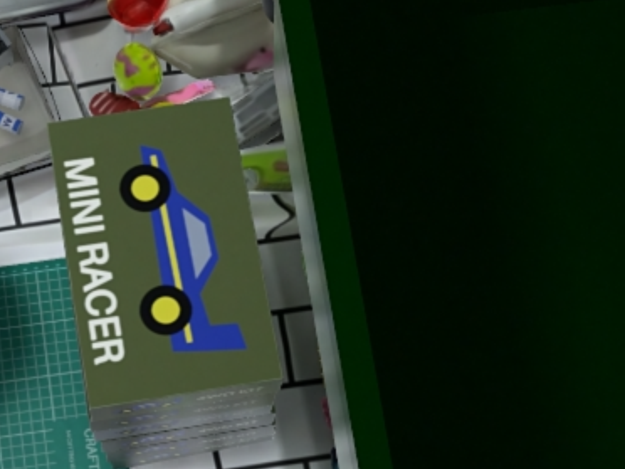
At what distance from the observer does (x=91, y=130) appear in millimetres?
1165

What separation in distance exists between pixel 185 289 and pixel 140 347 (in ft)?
0.183

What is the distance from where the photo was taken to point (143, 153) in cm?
116.2

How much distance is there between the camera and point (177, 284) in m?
1.129

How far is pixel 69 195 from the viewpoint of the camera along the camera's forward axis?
1145 mm

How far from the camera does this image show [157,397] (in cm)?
109.8

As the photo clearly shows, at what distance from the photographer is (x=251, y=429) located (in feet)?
4.147

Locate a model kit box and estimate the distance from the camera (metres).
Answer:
(133, 308), 1.119 metres

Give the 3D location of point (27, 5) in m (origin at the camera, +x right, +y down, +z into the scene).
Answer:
(-0.284, -0.228, 1.504)

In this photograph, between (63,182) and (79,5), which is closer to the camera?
(63,182)

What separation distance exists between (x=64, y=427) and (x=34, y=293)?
12.9 cm

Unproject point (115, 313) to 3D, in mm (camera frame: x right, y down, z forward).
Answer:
(-146, 58, 1116)

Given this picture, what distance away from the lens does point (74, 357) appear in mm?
1350

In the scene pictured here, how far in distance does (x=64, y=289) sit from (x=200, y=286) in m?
0.280

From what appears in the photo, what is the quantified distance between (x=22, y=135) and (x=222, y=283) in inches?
16.12

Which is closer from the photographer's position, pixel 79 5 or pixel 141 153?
pixel 141 153

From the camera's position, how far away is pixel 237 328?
1121 mm

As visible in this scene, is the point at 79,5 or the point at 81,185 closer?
the point at 81,185
